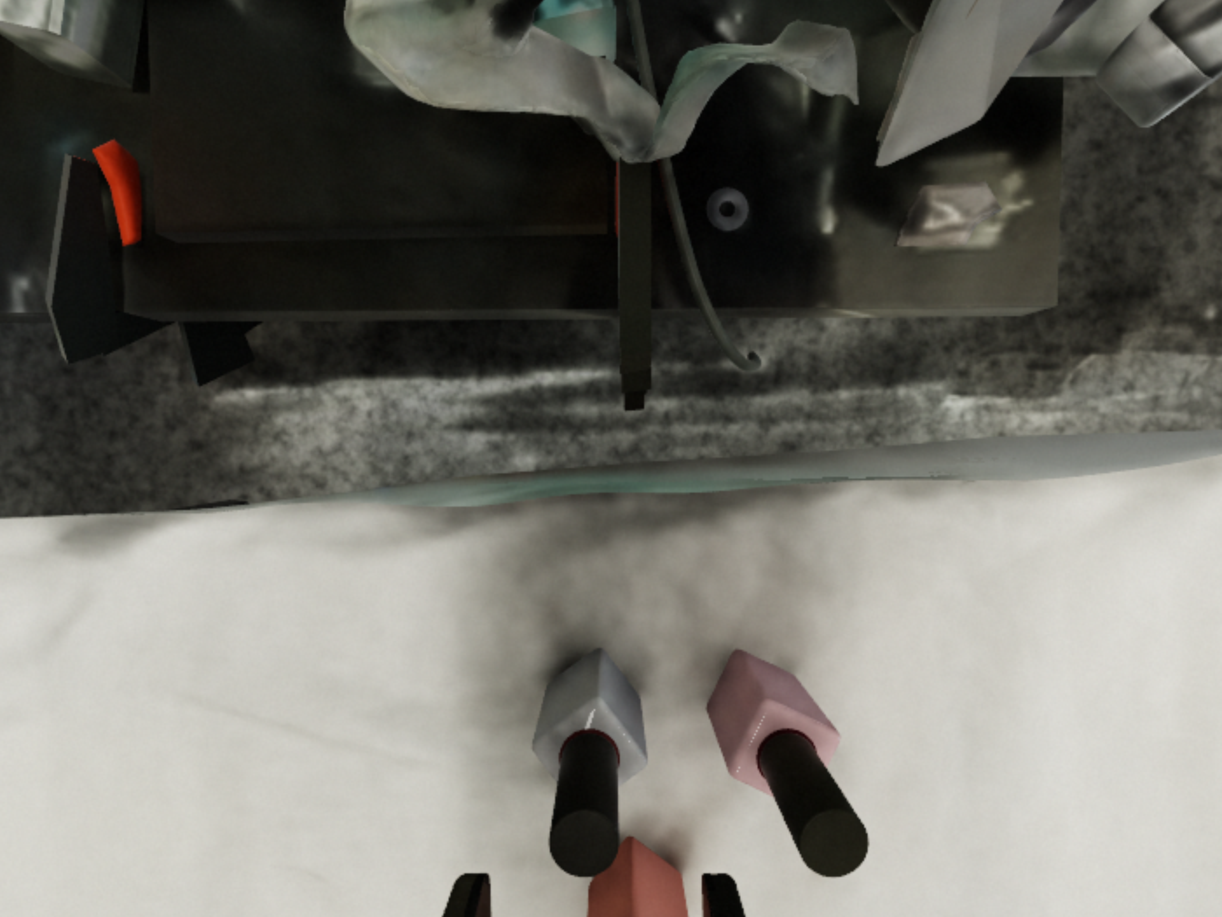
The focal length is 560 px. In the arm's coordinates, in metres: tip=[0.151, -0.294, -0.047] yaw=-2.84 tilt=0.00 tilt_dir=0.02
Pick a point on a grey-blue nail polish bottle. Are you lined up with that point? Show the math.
Grey-blue nail polish bottle: at (604, 697)
Spot straight below the gripper: (599, 788)
Offset right in the image ≈ 0.002 m
Offset up in the image ≈ 0.026 m
Image right, in the arm's axes = (cos(yaw), sin(yaw)) = (cos(-2.84), sin(-2.84)) = (-0.955, -0.297)
Image up, in the arm's axes = (-sin(yaw), cos(yaw)) = (0.297, -0.955)
Move = offset right · image right + offset up · image up = 0.002 · (-0.955, -0.297) + 0.026 · (0.297, -0.955) = (0.006, -0.025) m
Goal = tip + move = (0.151, -0.294) + (0.006, -0.025) = (0.157, -0.319) m
Length of the move = √(0.006² + (-0.025)²) = 0.026 m
Lined up (within 0.02 m)? 0.026 ≥ 0.02, so no
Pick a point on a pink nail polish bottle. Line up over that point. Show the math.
Pink nail polish bottle: at (751, 703)
Spot straight below the gripper: (599, 788)
Offset right in the image ≈ 0.048 m
Offset up in the image ≈ 0.023 m
Image right, in the arm's axes = (cos(yaw), sin(yaw)) = (cos(-2.84), sin(-2.84)) = (-0.955, -0.297)
Image up, in the arm's axes = (-sin(yaw), cos(yaw)) = (0.297, -0.955)
Move = offset right · image right + offset up · image up = 0.048 · (-0.955, -0.297) + 0.023 · (0.297, -0.955) = (-0.039, -0.036) m
Goal = tip + move = (0.151, -0.294) + (-0.039, -0.036) = (0.112, -0.330) m
Length of the move = √((-0.039)² + (-0.036)²) = 0.053 m
Lined up before the move (within 0.02 m)? 0.053 ≥ 0.02, so no
